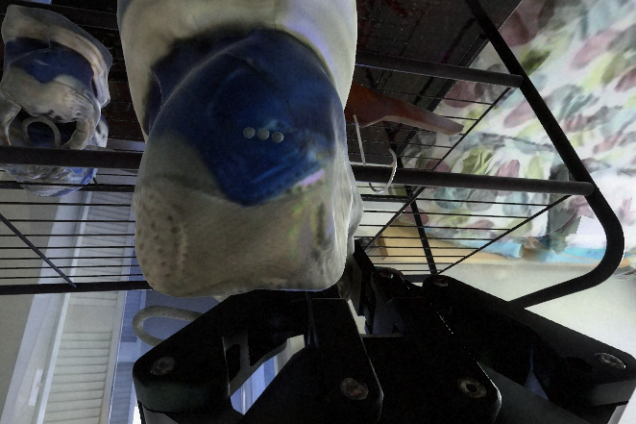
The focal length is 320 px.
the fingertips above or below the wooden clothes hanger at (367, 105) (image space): below
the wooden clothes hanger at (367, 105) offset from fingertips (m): 0.071 right, 0.076 up, 0.223 forward
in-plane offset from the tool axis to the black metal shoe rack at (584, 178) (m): 0.313 right, 0.000 up
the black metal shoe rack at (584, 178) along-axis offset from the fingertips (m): 0.192
